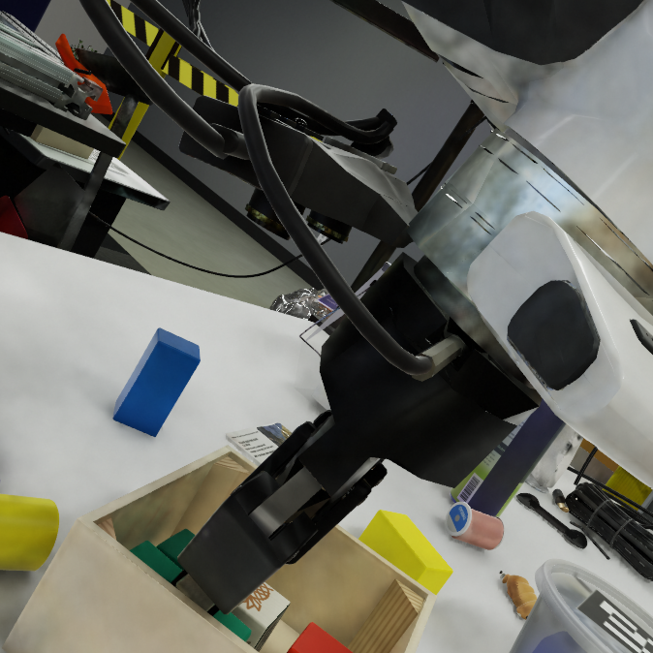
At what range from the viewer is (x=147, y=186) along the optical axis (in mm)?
1286

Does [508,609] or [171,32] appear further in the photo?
[508,609]

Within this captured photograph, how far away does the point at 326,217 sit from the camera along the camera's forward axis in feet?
1.045

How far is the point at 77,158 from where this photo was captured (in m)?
1.174

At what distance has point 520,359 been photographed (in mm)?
216

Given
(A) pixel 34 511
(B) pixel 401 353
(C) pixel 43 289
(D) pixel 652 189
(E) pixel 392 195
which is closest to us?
(B) pixel 401 353

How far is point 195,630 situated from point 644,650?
28.8cm

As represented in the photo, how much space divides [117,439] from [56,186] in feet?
1.652

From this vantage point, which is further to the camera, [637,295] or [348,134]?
[348,134]

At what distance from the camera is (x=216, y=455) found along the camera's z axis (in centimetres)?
39.6

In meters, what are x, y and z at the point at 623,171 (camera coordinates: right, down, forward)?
(0.087, -0.045, 0.224)

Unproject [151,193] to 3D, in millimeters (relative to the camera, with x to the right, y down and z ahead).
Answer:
(-275, -210, 1253)

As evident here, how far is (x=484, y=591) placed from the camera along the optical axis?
585mm

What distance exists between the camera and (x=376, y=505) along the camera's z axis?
62.0cm

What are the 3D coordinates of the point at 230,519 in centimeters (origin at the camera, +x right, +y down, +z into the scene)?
(-3.0, 6.0, 24.6)

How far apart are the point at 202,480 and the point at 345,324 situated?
149mm

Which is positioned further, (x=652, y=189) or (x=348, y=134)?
(x=348, y=134)

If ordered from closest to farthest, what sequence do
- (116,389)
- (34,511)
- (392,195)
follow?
(392,195)
(34,511)
(116,389)

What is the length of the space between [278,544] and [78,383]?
1.069 feet

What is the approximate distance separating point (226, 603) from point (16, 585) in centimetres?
11.3

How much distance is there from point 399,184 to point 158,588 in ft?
0.595

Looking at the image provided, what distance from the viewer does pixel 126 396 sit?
1.657ft

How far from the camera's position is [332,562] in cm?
39.8
